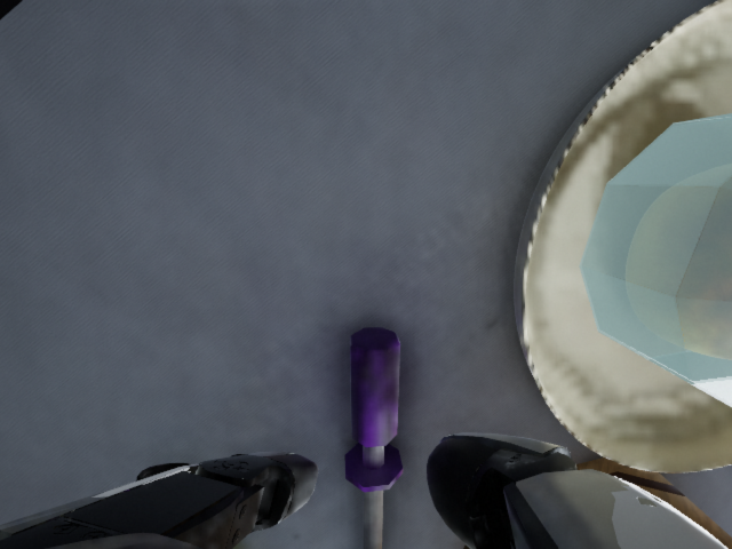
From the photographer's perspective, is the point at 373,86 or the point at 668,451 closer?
the point at 373,86

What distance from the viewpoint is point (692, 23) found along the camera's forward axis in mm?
111

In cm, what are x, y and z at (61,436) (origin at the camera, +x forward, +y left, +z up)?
(15.4, 12.7, -6.8)

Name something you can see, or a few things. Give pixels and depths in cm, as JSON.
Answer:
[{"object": "purple-handled rod", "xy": [376, 432], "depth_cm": 13.9}]

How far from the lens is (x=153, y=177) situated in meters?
0.132

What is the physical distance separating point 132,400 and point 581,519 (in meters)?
0.165

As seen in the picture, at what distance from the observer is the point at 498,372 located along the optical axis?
0.542ft

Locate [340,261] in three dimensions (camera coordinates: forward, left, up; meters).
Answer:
(0.146, 0.010, 0.005)

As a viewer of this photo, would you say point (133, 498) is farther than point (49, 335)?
No

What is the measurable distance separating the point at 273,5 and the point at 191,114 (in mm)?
47

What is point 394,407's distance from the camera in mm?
140

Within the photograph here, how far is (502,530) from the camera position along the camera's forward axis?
8.9 cm

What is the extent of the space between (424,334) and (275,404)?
74 millimetres

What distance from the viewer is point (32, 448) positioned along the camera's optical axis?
0.506 ft

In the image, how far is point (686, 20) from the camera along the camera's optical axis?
106mm

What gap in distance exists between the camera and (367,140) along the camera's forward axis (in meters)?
0.135

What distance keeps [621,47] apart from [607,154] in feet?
0.135

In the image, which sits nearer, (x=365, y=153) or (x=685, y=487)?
(x=365, y=153)
